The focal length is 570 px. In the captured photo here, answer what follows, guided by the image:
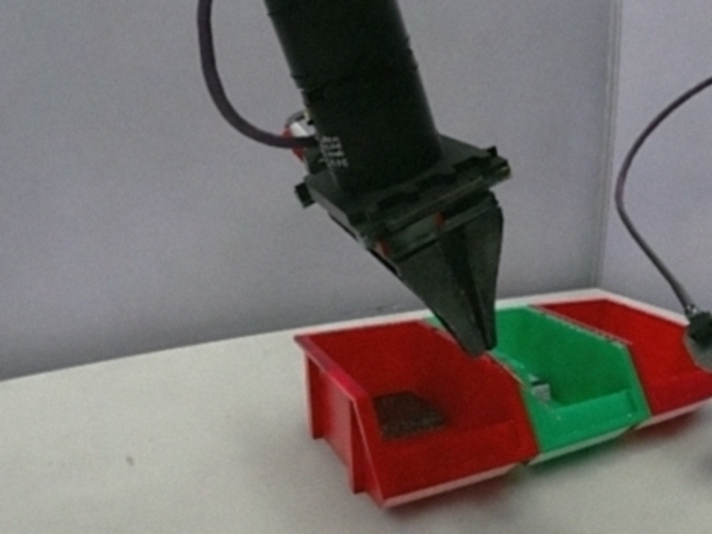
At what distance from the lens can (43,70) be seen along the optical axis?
61.2 centimetres

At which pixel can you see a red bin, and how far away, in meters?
[458,459], 0.347 meters

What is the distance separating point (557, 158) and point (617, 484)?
73.0 centimetres

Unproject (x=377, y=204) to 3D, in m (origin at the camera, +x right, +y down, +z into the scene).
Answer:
(0.009, -0.028, 0.256)

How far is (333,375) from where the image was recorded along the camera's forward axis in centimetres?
38.2

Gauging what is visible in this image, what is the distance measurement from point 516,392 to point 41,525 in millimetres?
351

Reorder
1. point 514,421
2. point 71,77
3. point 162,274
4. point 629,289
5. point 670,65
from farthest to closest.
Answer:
point 629,289
point 670,65
point 162,274
point 71,77
point 514,421

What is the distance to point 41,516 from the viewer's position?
0.341m

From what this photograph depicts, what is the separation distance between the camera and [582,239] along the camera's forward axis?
3.412 feet

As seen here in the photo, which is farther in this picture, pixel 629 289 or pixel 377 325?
pixel 629 289

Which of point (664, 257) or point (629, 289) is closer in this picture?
point (664, 257)

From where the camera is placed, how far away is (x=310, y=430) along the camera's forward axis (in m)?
0.455

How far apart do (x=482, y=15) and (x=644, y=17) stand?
35.3 centimetres

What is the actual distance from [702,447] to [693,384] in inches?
2.43

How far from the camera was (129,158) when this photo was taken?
680mm

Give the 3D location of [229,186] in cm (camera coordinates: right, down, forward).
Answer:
(-16.8, -10.8, 74.2)

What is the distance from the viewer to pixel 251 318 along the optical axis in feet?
2.568

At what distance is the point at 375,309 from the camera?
86.5cm
